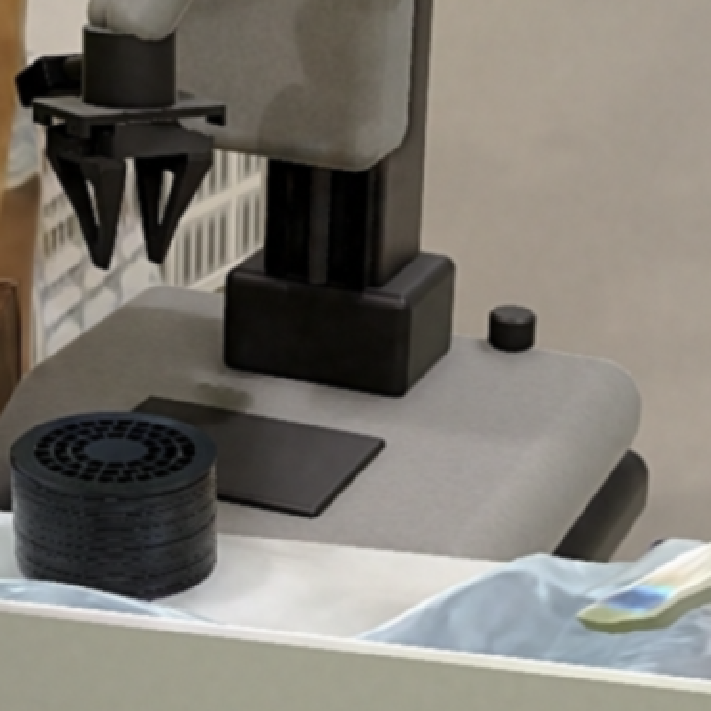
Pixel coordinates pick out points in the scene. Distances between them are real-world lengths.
point x=311, y=225 to point x=639, y=641 dist:
1.04 m.
greater camera distance (point x=495, y=445, point x=455, y=200):
Point x=455, y=200.
point x=639, y=641 distance from lens:
1.05 m.
lens-to-point x=311, y=225 distance:
2.06 m.
